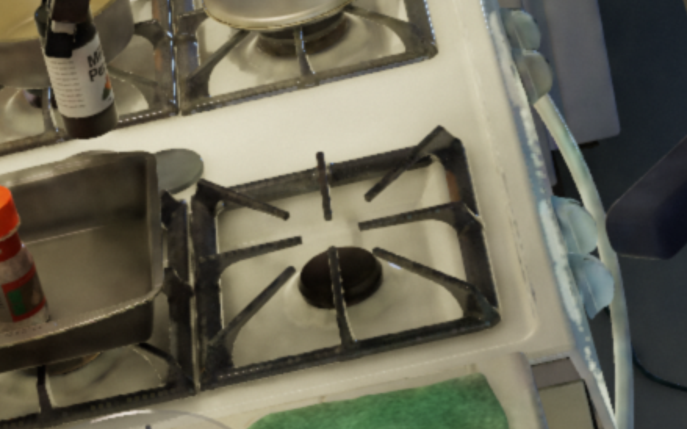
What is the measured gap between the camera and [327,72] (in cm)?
228.9

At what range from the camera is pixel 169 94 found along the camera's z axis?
2.313m

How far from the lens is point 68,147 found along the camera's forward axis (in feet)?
7.520

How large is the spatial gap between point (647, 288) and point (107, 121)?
1.563m

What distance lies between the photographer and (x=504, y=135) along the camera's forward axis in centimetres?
215.2

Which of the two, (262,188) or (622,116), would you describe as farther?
(622,116)

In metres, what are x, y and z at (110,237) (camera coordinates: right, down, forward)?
(-0.187, 0.018, 2.104)

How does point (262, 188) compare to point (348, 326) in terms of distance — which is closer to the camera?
point (348, 326)

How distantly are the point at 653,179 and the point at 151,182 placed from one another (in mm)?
709

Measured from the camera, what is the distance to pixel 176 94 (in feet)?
7.600

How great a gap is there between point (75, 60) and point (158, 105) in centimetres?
27.6

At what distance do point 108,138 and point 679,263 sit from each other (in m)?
1.413

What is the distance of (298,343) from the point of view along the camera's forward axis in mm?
2032

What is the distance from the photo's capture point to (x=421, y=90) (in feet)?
7.369

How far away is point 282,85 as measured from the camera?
2.288m

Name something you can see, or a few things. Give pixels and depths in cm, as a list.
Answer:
- stove knob (570, 221): 214.0 cm
- burner grate (210, 201): 214.4 cm
- spice jar (13, 309): 199.7 cm

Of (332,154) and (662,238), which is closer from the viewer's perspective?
(662,238)

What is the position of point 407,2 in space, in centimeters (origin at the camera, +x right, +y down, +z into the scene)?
(5.8, -19.1, 237.0)
